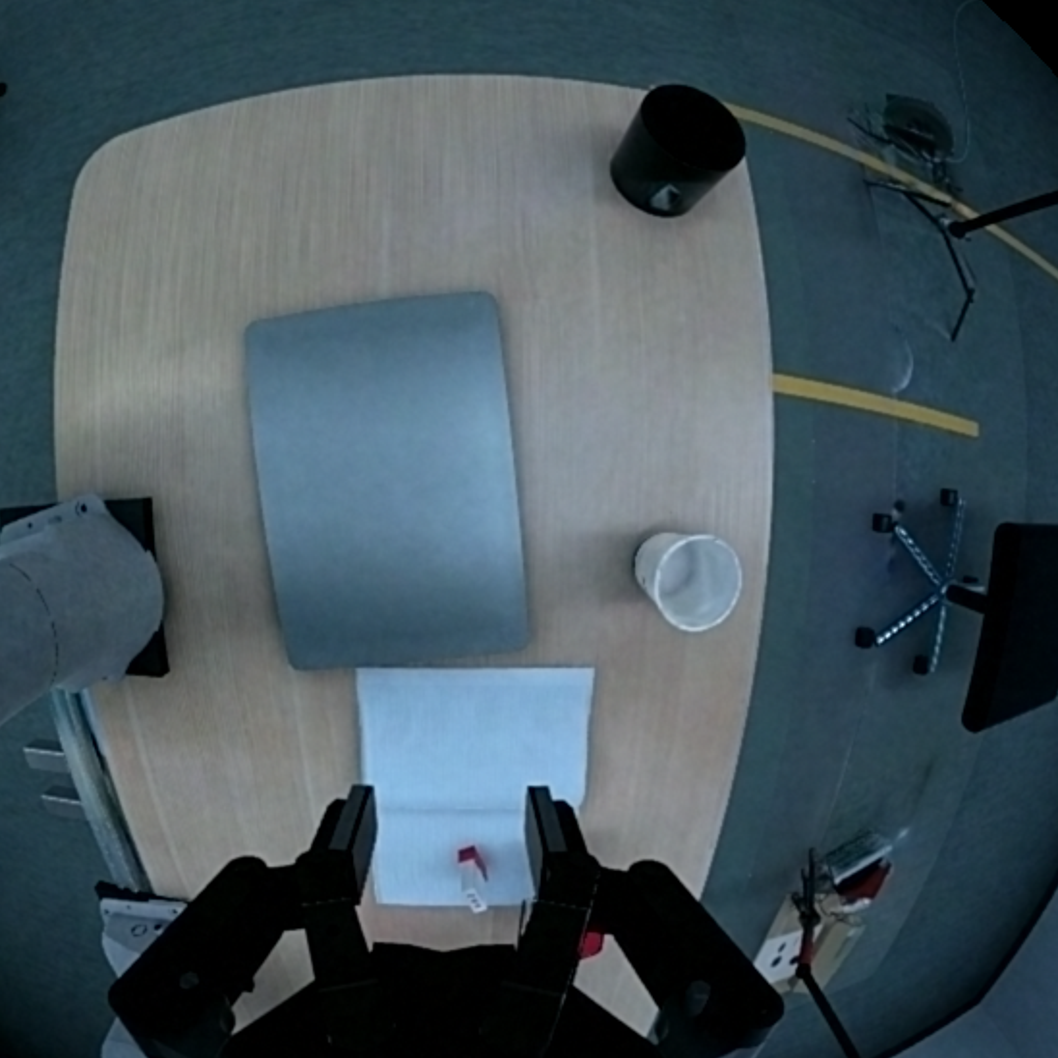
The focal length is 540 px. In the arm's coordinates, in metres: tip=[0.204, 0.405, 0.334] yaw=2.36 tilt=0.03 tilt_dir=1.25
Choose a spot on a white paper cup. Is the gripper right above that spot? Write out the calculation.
White paper cup: at (697, 562)
Where the gripper would land: (453, 596)
Gap right in the picture ≈ 0.212 m
Gap up in the picture ≈ 0.030 m
Picture right, in the arm's axes = (cos(yaw), sin(yaw)) = (cos(2.36), sin(2.36)) = (-0.710, 0.704)
Picture up, in the arm's axes = (-sin(yaw), cos(yaw)) = (-0.704, -0.710)
Move = gap right · picture right + gap up · picture up = 0.212 · (-0.710, 0.704) + 0.030 · (-0.704, -0.710) = (-0.172, 0.128) m
Goal = tip + move = (0.204, 0.405) + (-0.172, 0.128) = (0.032, 0.533) m
Distance to move = √((-0.172)² + 0.128²) = 0.214 m
Lined up (within 0.02 m)? 0.214 ≥ 0.02, so no
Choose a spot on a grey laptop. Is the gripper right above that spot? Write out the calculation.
Grey laptop: at (369, 454)
Where the gripper would land: (453, 596)
Gap right in the picture ≈ -0.067 m
Gap up in the picture ≈ 0.117 m
Picture right, in the arm's axes = (cos(yaw), sin(yaw)) = (cos(2.36), sin(2.36)) = (-0.710, 0.704)
Picture up, in the arm's axes = (-sin(yaw), cos(yaw)) = (-0.704, -0.710)
Move = gap right · picture right + gap up · picture up = -0.067 · (-0.710, 0.704) + 0.117 · (-0.704, -0.710) = (-0.035, -0.130) m
Goal = tip + move = (0.204, 0.405) + (-0.035, -0.130) = (0.169, 0.275) m
Distance to move = √((-0.035)² + (-0.130)²) = 0.135 m
Lined up (within 0.02 m)? 0.135 ≥ 0.02, so no
